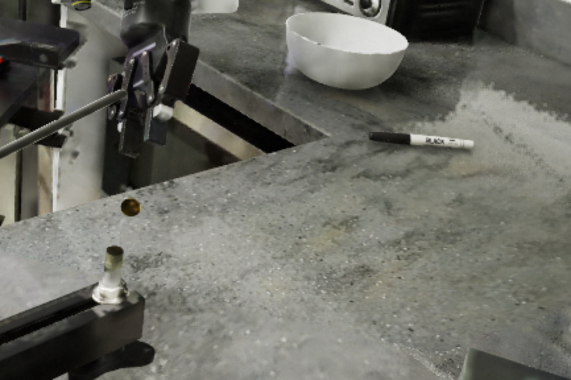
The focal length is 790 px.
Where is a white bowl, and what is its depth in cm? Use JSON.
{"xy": [331, 41], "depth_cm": 116.6}
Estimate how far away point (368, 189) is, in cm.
81.5
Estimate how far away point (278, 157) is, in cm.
84.6
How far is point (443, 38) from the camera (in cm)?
138.9
